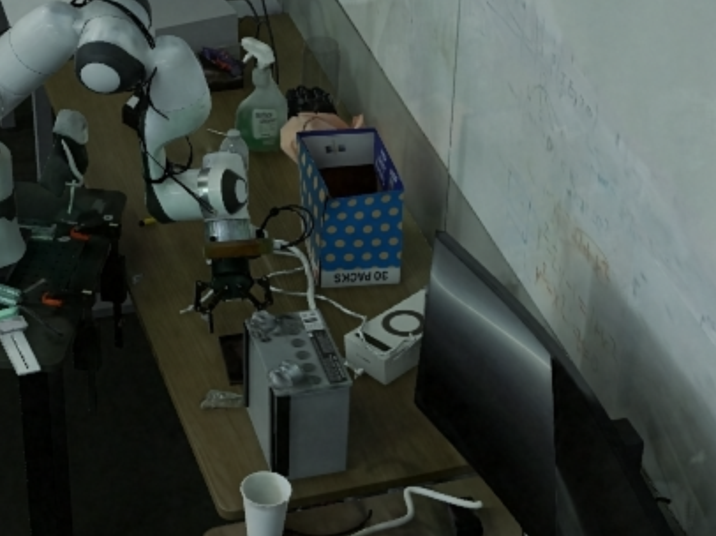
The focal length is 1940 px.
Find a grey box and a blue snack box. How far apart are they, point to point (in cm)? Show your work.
Grey box: pixel (313, 422), depth ≈ 341.1 cm
Blue snack box: pixel (341, 247), depth ≈ 392.0 cm
Offset across the image ≈ 31.2 cm
Depth offset = 392.0 − 341.1 = 50.9 cm
Distance = √(offset across the image² + depth offset²) = √(31.2² + 50.9²) = 59.7 cm
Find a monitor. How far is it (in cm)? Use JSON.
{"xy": [535, 427], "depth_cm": 302.3}
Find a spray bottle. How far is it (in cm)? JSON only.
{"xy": [265, 108], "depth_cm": 432.1}
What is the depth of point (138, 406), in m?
4.744
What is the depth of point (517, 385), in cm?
305.1
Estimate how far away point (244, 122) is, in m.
4.347
